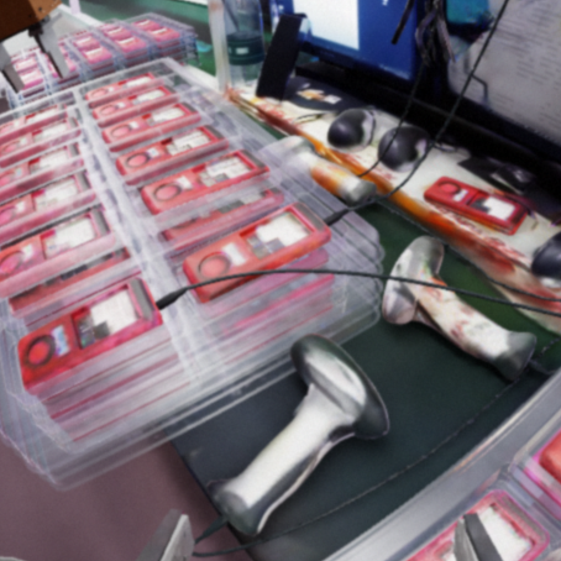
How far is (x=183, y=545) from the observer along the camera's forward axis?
0.132 meters

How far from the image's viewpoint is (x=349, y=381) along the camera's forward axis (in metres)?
0.311

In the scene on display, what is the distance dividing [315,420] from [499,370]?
15.8 centimetres

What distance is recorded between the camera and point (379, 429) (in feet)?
0.994

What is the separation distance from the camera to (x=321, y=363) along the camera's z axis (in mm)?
327

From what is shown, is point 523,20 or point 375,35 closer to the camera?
point 523,20

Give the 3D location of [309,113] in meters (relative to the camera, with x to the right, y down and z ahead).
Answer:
(0.041, -0.252, 0.681)

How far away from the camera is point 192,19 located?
4.891ft

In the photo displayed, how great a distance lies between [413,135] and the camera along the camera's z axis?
0.551 m

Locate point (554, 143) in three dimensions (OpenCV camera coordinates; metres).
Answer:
(0.301, -0.149, 0.445)

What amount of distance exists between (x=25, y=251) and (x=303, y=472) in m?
0.279

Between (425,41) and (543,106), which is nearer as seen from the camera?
(543,106)

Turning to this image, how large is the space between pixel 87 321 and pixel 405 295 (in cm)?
24.7

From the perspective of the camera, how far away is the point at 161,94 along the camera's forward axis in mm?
577

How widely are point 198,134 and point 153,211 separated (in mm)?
140

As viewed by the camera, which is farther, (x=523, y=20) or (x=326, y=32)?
(x=326, y=32)

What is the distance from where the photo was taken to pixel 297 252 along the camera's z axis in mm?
353
